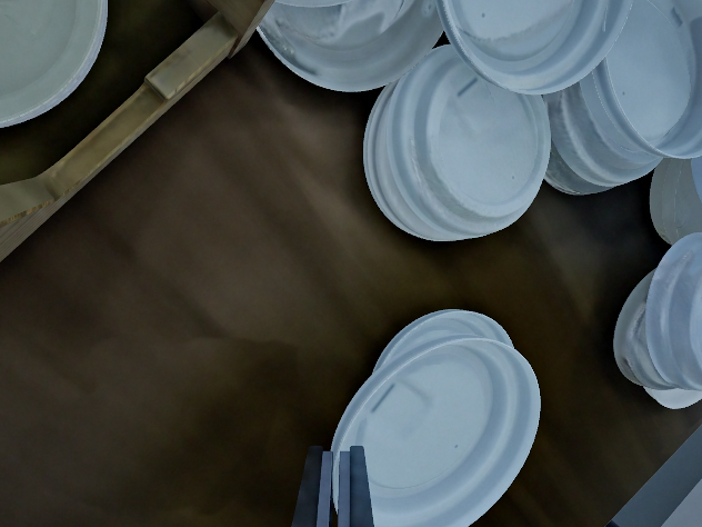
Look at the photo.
In camera coordinates, the white lid at [453, 161] has a depth of 17.4 centimetres.
Pixel [402, 103] and pixel [224, 487] are 18.4 centimetres apart.
In this image, the depth of pixel [698, 318] is roughly 22.9 centimetres.
